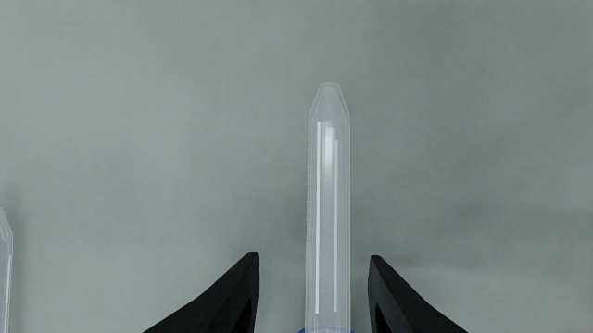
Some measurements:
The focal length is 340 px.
Input: what depth is the blue capped tube at pixel column 326, row 252 at
I need it in cm. Round it.
Output: Estimated at 12 cm.
Input: Compute the norm of the vector from the blue capped tube at pixel column 326, row 252 to the point at column 426, row 320. I need it in cm. Round it.
Output: Roughly 5 cm.
Input: Looking at this photo, would you say the point at column 426, row 320 is nearer to the camera than the point at column 246, row 328? Reply YES or NO.
Output: YES.
Input: Estimate the distance from the camera to the point at column 436, row 328. I need it in cm. Round it.
Output: 7 cm from the camera.
